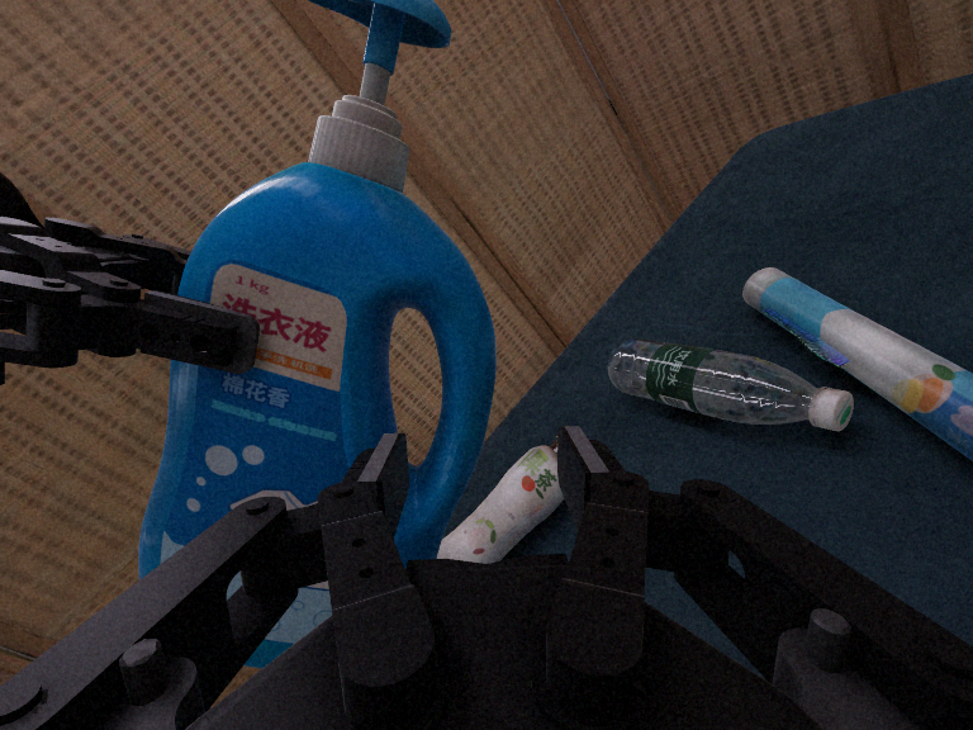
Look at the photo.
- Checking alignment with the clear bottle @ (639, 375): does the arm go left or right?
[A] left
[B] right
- B
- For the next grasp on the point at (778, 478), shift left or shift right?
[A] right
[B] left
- A
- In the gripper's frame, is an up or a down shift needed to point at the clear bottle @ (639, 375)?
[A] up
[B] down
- B
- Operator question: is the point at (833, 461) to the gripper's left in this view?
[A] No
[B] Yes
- A
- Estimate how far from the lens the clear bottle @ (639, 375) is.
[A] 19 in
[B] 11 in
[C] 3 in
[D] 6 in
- A
